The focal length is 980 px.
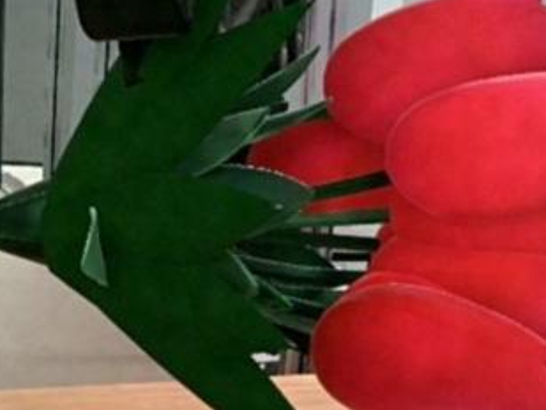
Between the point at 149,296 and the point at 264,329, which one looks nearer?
the point at 264,329

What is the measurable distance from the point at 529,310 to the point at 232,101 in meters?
0.090

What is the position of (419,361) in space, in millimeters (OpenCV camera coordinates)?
(34, 36, 226)

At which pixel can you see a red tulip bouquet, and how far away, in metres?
(534, 230), 0.244 metres

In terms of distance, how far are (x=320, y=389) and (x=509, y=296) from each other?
24.2cm

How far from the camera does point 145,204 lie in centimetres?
25.5

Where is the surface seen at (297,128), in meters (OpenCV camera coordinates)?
(0.007, -0.021, 0.273)

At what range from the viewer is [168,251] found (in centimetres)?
25.2

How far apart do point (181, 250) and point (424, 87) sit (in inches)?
2.88

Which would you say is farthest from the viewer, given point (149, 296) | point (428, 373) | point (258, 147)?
point (258, 147)

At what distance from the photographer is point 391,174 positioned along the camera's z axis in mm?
252

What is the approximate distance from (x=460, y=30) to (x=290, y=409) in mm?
101

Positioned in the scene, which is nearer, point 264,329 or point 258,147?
point 264,329

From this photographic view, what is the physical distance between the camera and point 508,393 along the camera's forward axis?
0.220 metres

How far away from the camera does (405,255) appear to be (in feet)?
0.849

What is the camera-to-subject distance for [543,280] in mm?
245

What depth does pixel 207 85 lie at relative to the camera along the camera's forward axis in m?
0.239

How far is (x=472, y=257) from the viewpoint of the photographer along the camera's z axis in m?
0.250
